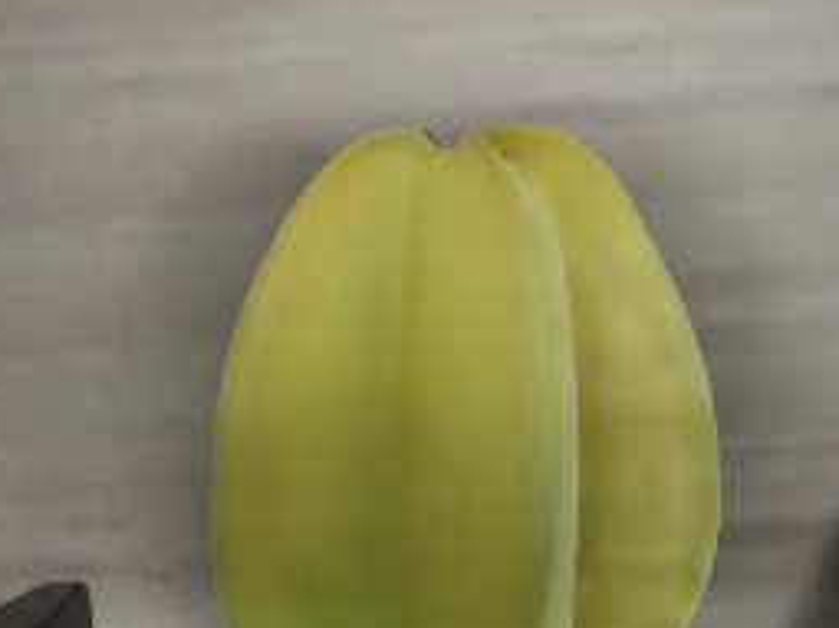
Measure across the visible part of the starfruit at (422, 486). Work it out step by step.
Actual span ≈ 5.6 cm
Edge pixels: (210, 486), (720, 486)
Span in the image = 720 - 210 = 510 px
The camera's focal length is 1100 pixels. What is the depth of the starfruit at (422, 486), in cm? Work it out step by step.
Distance = focal length * actual span / span in the image = 1100 * 5.6 / 510 = 12.1 cm
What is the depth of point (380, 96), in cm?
14.5
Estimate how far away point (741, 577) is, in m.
0.170
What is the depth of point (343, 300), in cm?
11.2
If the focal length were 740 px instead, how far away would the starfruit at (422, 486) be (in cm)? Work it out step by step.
Distance = focal length * actual span / span in the image = 740 * 5.6 / 510 = 8.1 cm
